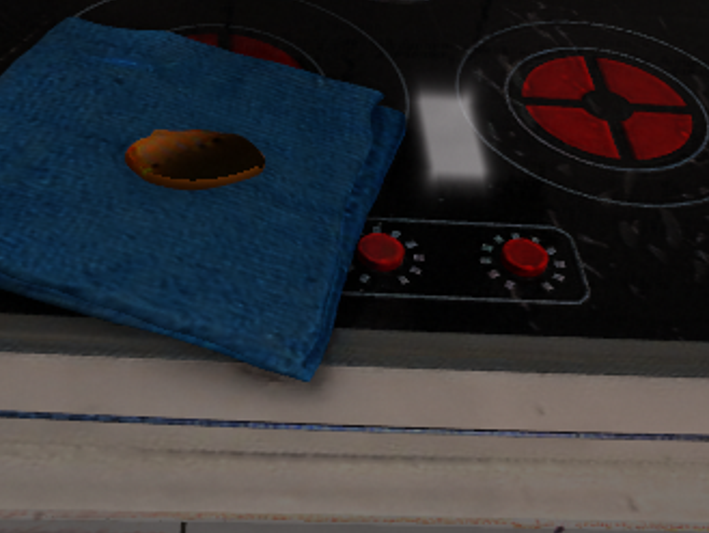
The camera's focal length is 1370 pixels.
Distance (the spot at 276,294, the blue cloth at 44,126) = 8.5 cm
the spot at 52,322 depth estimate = 31.3 cm
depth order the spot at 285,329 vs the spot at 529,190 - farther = The spot at 529,190
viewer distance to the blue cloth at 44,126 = 35.6 cm
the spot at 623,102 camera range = 41.1 cm
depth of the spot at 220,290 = 31.8 cm
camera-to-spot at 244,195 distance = 34.3 cm
